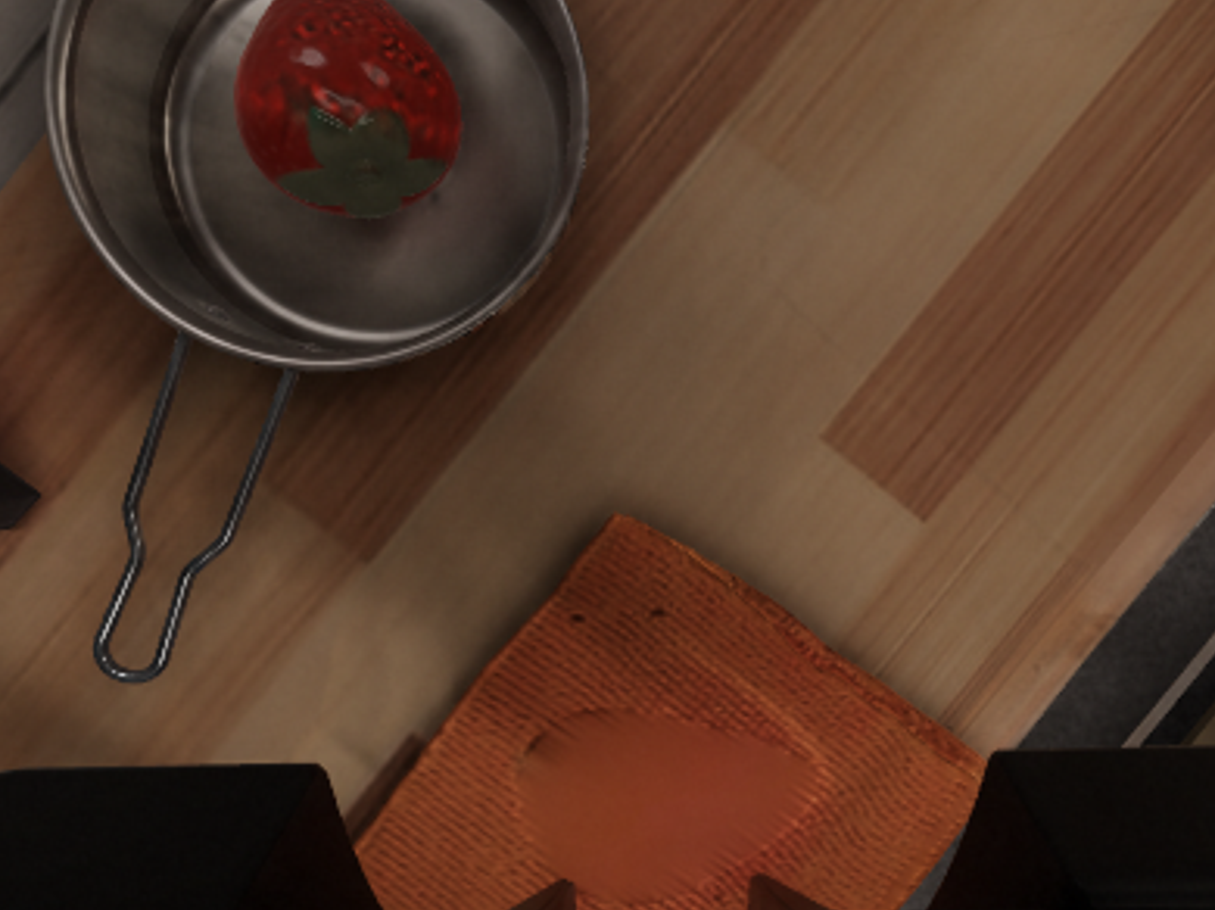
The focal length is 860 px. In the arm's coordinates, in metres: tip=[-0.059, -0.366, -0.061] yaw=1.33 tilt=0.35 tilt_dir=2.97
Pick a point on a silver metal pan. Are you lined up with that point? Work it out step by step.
Silver metal pan: pixel (387, 300)
Spot straight below the gripper: (667, 798)
Error right in the picture ≈ -0.060 m
Error up in the picture ≈ 0.108 m
Picture right, in the arm's axes = (cos(yaw), sin(yaw)) = (cos(1.33), sin(1.33)) = (0.238, 0.971)
Picture up, in the arm's axes = (-sin(yaw), cos(yaw)) = (-0.971, 0.238)
Move = error right * picture right + error up * picture up = -0.060 * (0.238, 0.971) + 0.108 * (-0.971, 0.238) = (-0.119, -0.033) m
New position = tip + move = (-0.059, -0.366) + (-0.119, -0.033) = (-0.178, -0.399) m
Distance to move = sqrt((-0.119)^2 + (-0.033)^2) = 0.123 m
Lined up (within 0.02 m)? 0.123 >= 0.02, so no
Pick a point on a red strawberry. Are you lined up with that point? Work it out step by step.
Red strawberry: pixel (344, 119)
Spot straight below the gripper: (667, 798)
Error right in the picture ≈ -0.054 m
Error up in the picture ≈ 0.134 m
Picture right, in the arm's axes = (cos(yaw), sin(yaw)) = (cos(1.33), sin(1.33)) = (0.238, 0.971)
Picture up, in the arm's axes = (-sin(yaw), cos(yaw)) = (-0.971, 0.238)
Move = error right * picture right + error up * picture up = -0.054 * (0.238, 0.971) + 0.134 * (-0.971, 0.238) = (-0.143, -0.021) m
New position = tip + move = (-0.059, -0.366) + (-0.143, -0.021) = (-0.202, -0.387) m
Distance to move = sqrt((-0.143)^2 + (-0.021)^2) = 0.145 m
Lined up (within 0.02 m)? 0.145 >= 0.02, so no
